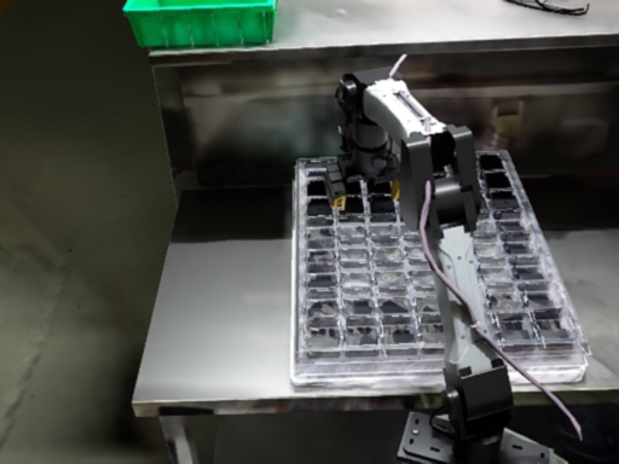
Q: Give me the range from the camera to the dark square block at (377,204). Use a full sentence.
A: The dark square block at (377,204) is at a depth of 1.30 metres.
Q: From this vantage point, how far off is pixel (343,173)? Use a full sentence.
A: Measured from the camera, pixel (343,173) is 1.17 metres away.
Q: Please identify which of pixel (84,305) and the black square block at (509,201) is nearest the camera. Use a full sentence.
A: Comparing pixel (84,305) with the black square block at (509,201), the nearer to the camera is the black square block at (509,201).
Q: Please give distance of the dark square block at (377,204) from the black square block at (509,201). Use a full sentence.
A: Measured in 3D, the distance from the dark square block at (377,204) to the black square block at (509,201) is 0.25 metres.
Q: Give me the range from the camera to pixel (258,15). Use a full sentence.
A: Relative to the camera, pixel (258,15) sits at a depth of 1.08 metres.
